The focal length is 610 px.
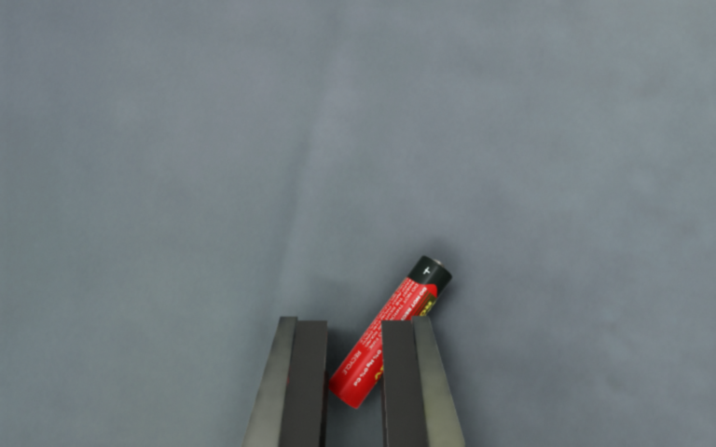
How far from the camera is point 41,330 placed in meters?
0.190

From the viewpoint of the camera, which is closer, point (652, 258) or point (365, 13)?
point (652, 258)

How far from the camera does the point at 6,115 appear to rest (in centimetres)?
21.0

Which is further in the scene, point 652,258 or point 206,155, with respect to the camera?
point 206,155

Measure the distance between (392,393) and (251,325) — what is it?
6.7cm

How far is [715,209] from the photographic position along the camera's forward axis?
17.5 centimetres

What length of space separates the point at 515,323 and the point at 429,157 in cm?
5.6

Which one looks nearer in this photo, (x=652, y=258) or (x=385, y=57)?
(x=652, y=258)

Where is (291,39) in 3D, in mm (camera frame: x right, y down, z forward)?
(-22, -62, 204)

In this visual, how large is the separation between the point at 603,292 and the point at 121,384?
145mm

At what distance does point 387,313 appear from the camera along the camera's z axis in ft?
0.521

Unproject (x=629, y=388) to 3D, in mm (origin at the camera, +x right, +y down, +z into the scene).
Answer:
(75, 45, 167)

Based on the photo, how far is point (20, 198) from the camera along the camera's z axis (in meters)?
0.202

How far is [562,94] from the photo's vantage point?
0.618 ft

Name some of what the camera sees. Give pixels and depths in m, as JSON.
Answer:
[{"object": "red battery", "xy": [419, 289], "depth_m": 0.158}]

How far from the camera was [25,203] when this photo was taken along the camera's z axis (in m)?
0.201

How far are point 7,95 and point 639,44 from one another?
0.693ft

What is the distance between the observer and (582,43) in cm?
19.2
